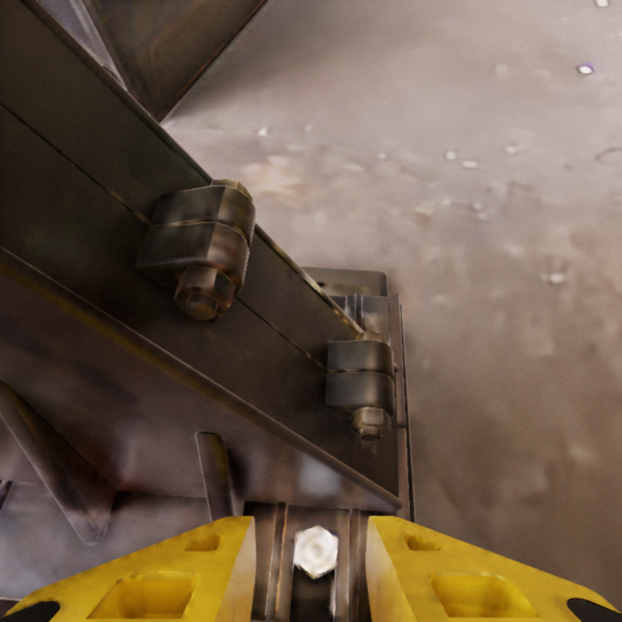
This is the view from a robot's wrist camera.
The distance of the surface at [250, 469] from the surface at [568, 598] is about 6cm.
The range from the camera to the surface at [250, 469] is 10cm.
Seen from the camera, the bolt at [315, 547] lies at a depth of 11cm.
The scene depth at the surface at [403, 423] is 13cm.
